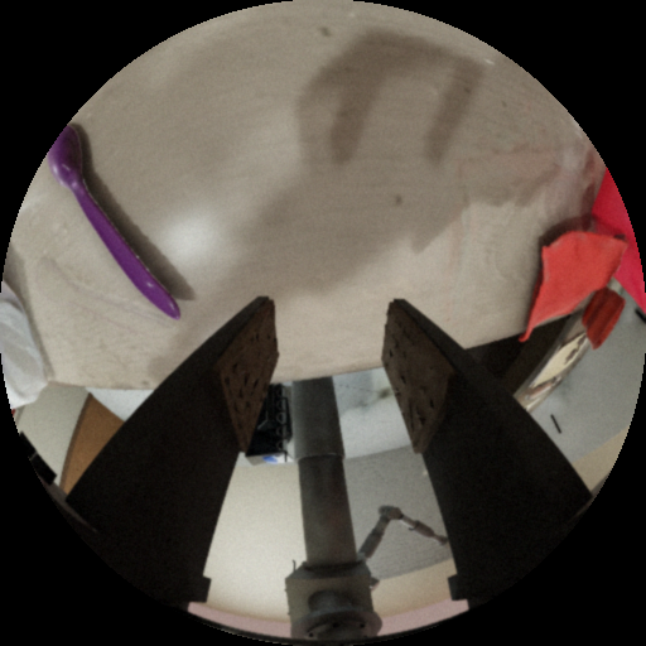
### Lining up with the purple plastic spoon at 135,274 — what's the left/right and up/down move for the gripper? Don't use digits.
Twelve centimetres left; two centimetres up.

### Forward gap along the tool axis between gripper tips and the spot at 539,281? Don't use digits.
Seven centimetres.

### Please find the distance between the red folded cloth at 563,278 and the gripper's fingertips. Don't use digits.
Twenty-three centimetres.

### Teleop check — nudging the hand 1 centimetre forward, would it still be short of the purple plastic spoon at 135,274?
Yes.

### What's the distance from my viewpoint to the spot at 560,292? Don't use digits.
Thirteen centimetres.

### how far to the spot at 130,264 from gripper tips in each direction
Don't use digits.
Twelve centimetres left; three centimetres up; two centimetres forward.

